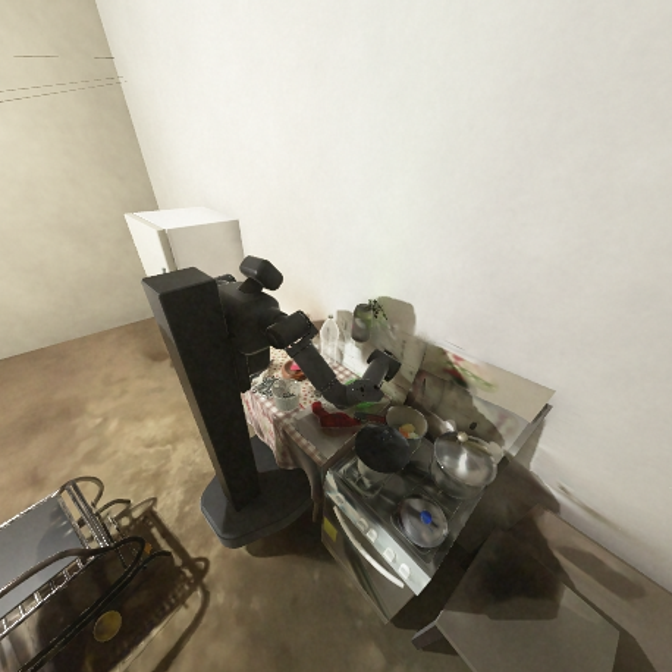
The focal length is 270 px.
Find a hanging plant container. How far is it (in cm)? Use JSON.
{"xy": [364, 332], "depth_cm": 136.5}
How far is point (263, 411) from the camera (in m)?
1.48
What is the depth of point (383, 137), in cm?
99.4
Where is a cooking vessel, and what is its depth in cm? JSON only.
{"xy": [395, 417], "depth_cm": 128.9}
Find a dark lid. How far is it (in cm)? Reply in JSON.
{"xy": [395, 455], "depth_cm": 98.5}
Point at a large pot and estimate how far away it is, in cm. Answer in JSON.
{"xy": [436, 471], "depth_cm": 106.1}
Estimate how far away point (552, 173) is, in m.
0.72
